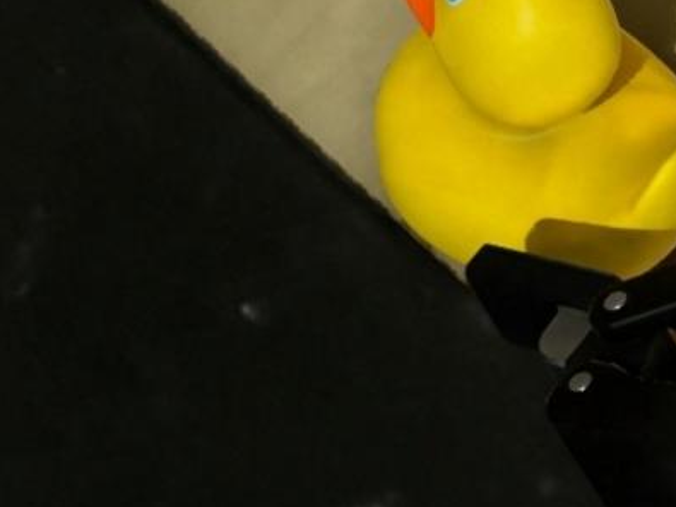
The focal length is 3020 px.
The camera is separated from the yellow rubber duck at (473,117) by 61.3 centimetres.
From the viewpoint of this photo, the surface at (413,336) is 61.8 centimetres away.
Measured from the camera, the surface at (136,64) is 65.7 centimetres away.
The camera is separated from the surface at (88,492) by 60.6 centimetres.
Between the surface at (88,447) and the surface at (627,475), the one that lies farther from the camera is the surface at (88,447).
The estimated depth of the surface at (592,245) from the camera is 60.1 centimetres.
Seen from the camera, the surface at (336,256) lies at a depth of 62.9 centimetres.
